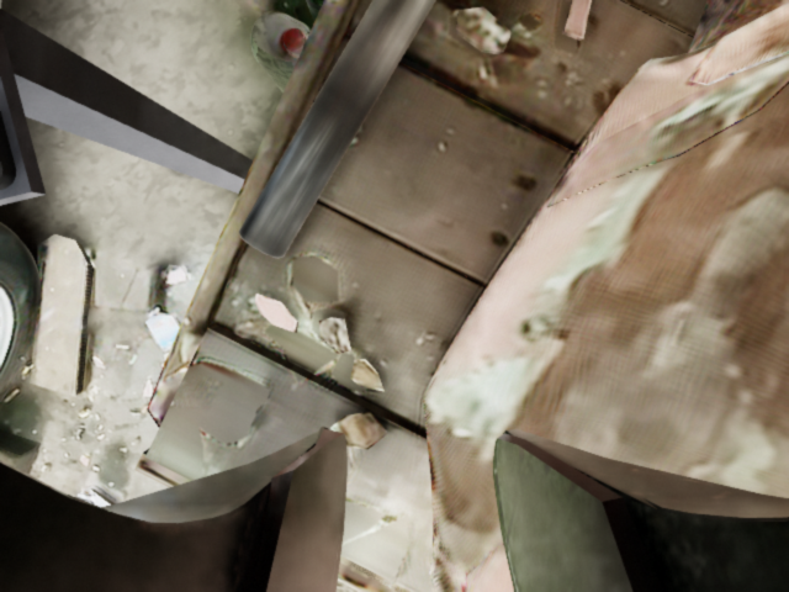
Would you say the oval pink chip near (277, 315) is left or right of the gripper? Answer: Left.
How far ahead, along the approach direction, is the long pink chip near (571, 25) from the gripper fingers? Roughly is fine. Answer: About 25 centimeters.
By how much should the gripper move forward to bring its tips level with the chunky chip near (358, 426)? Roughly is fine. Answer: About 14 centimeters.
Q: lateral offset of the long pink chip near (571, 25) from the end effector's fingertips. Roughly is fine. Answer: 9 centimeters right.
